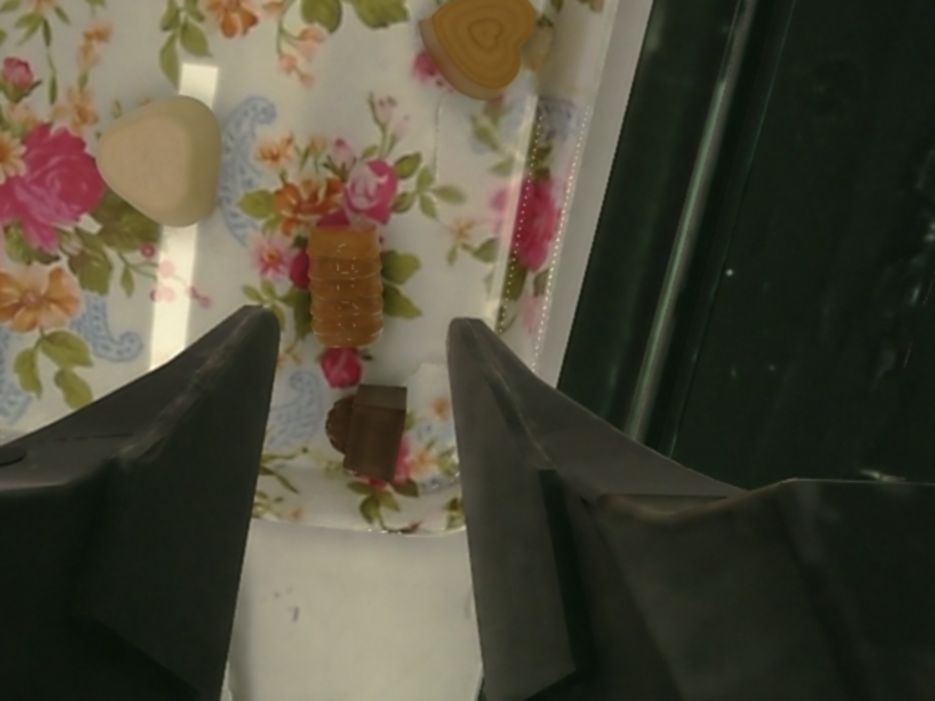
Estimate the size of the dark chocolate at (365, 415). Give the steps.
Actual size ≈ 2.5 cm
Opposite edges: (355, 472), (372, 384)
Apparent size = √((372 − 355)² + (472 − 384)²) = 90 px
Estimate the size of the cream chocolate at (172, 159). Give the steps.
Actual size ≈ 3.1 cm
Opposite edges: (126, 113), (214, 201)
Apparent size = √((214 − 126)² + (201 − 113)²) = 124 px
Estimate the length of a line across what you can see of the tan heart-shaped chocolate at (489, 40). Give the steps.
Actual size ≈ 2.8 cm
Opposite edges: (436, 67), (535, 17)
Apparent size = √((535 − 436)² + (67 − 17)²) = 111 px
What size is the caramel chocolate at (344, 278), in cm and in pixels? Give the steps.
Actual size ≈ 3.3 cm
Opposite edges: (342, 224), (348, 347)
Apparent size = √((348 − 342)² + (347 − 224)²) = 123 px
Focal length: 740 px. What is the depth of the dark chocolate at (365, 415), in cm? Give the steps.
Depth = focal length × actual size ÷ apparent size = 740 × 2.5 ÷ 90 = 20.6 cm
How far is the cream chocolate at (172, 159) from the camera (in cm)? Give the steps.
Depth = focal length × actual size ÷ apparent size = 740 × 3.1 ÷ 124 = 18.5 cm
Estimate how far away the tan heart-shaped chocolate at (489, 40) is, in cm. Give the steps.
Depth = focal length × actual size ÷ apparent size = 740 × 2.8 ÷ 111 = 18.7 cm
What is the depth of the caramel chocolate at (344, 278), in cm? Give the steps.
Depth = focal length × actual size ÷ apparent size = 740 × 3.3 ÷ 123 = 19.9 cm
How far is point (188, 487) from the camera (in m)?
0.095
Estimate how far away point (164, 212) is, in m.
0.184
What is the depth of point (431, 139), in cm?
20.0
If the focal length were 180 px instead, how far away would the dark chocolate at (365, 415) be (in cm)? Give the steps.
Depth = focal length × actual size ÷ apparent size = 180 × 2.5 ÷ 90 = 5.0 cm
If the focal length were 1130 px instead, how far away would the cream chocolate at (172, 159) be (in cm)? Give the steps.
Depth = focal length × actual size ÷ apparent size = 1130 × 3.1 ÷ 124 = 28.2 cm
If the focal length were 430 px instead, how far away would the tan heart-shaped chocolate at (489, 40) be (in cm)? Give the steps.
Depth = focal length × actual size ÷ apparent size = 430 × 2.8 ÷ 111 = 10.8 cm
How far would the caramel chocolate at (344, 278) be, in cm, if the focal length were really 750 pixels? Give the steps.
Depth = focal length × actual size ÷ apparent size = 750 × 3.3 ÷ 123 = 20.1 cm
